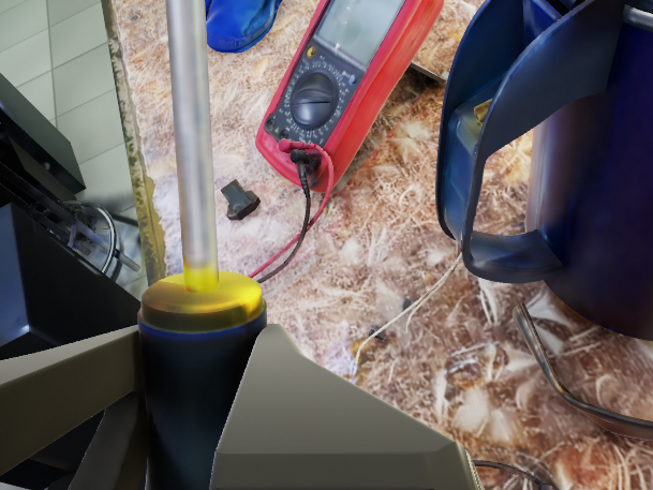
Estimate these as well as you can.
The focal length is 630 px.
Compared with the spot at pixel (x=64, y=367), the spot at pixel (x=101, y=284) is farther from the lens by 121.2 cm.
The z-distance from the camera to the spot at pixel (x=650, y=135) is 24.8 cm.
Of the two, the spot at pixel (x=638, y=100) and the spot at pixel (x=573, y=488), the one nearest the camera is the spot at pixel (x=638, y=100).
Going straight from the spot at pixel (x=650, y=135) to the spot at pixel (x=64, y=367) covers 24.0 cm.
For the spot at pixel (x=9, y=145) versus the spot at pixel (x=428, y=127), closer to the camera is the spot at pixel (x=428, y=127).
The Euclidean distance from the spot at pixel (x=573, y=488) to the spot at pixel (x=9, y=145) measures 189.5 cm.
